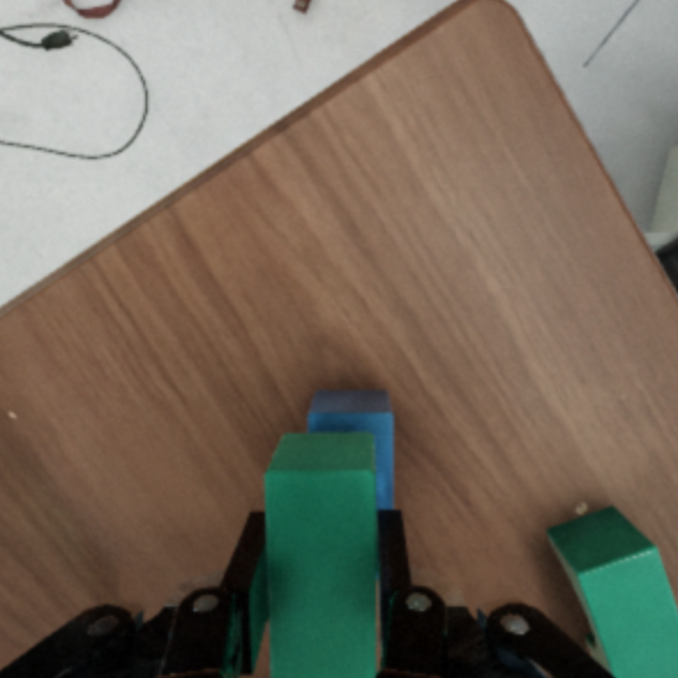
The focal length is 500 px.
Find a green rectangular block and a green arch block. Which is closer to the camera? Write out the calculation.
Green rectangular block: pixel (307, 646), depth ≈ 13.1 cm
Green arch block: pixel (651, 637), depth ≈ 17.3 cm
Comparison: 13.1 < 17.3
Closer to the camera: green rectangular block
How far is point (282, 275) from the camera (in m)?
0.189
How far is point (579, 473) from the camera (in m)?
0.198
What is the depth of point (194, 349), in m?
0.192
